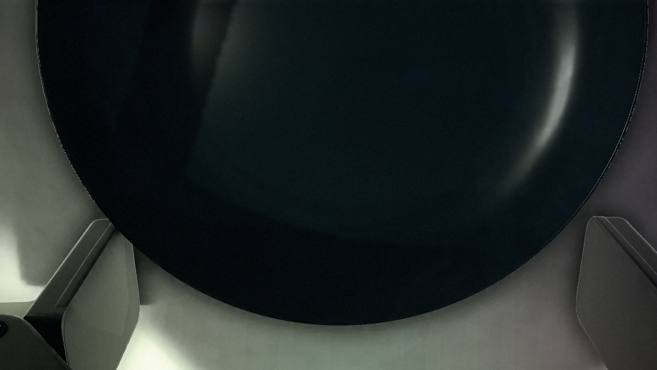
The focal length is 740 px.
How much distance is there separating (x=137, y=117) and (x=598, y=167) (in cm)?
8.1

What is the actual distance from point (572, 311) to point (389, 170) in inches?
1.94

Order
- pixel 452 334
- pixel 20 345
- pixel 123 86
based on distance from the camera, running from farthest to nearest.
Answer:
pixel 452 334 > pixel 123 86 > pixel 20 345

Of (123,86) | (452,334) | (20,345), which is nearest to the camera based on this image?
(20,345)

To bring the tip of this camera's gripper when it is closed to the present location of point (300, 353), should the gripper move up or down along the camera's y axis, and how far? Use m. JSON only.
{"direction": "down", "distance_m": 0.025}

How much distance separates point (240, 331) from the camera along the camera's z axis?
150 mm

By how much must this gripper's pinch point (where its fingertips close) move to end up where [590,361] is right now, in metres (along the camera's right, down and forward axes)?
(0.049, 0.027, 0.000)

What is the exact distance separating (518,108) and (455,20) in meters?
0.019

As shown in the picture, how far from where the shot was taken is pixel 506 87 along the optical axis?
0.129m

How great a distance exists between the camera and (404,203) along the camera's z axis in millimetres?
137

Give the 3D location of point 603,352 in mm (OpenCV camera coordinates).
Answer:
(48, 29, 130)

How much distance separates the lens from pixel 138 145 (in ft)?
0.428

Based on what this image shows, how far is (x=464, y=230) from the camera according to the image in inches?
5.38

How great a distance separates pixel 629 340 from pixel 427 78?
5.4cm

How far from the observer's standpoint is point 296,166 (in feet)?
0.440

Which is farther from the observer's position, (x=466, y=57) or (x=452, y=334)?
(x=452, y=334)

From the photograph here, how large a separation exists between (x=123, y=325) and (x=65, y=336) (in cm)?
2.9

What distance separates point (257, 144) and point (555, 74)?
5.3 cm

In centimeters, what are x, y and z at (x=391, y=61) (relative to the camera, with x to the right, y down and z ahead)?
(1.1, -2.1, 12.7)

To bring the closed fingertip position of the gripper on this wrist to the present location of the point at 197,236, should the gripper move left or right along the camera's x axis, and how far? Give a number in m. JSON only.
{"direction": "left", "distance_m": 0.030}

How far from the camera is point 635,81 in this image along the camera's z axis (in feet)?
0.397

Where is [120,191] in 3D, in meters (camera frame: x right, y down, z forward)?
(-0.037, 0.001, 0.131)

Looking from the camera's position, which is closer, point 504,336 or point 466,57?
point 466,57

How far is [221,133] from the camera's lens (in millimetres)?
132

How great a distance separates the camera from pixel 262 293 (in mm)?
138

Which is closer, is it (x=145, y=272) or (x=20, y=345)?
(x=20, y=345)

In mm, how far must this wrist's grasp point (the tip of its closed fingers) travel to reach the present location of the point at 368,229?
15
